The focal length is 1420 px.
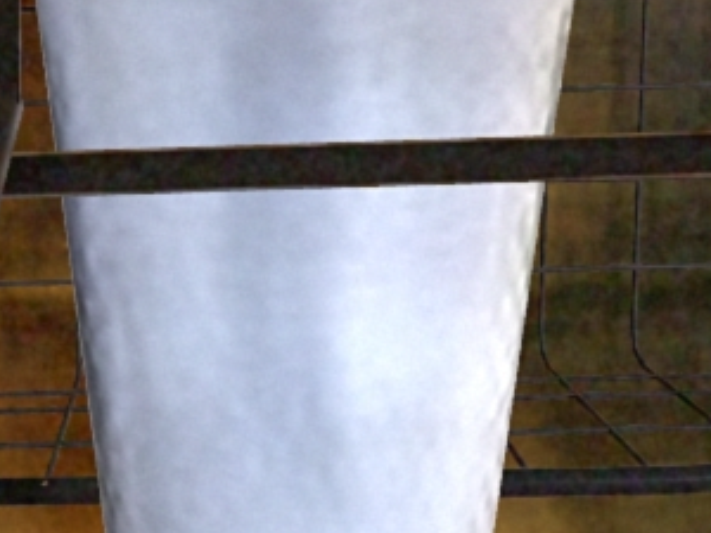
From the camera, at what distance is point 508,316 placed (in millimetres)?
93

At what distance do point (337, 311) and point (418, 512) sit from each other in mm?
14

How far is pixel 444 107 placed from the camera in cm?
8.9

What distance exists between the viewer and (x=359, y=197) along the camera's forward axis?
3.46 inches

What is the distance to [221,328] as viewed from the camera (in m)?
0.088

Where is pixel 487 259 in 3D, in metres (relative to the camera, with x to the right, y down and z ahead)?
(0.008, 0.000, 0.091)

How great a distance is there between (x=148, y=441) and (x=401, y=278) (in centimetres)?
1.9

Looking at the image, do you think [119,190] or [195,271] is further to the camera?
[195,271]

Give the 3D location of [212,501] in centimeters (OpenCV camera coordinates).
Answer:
(-0.9, 1.5, 8.9)

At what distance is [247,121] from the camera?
0.087m

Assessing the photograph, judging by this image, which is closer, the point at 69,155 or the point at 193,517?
the point at 69,155

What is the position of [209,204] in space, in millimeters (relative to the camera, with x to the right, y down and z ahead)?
(-9, -4, 87)

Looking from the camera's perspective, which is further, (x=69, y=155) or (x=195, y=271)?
(x=195, y=271)

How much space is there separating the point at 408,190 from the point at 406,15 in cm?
1.0

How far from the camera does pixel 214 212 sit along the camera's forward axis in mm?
87

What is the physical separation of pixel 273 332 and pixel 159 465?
0.038 ft

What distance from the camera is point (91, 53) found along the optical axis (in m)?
0.086

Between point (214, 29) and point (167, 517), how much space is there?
0.031m

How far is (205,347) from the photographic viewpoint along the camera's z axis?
0.088m

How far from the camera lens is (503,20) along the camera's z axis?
8.9 centimetres
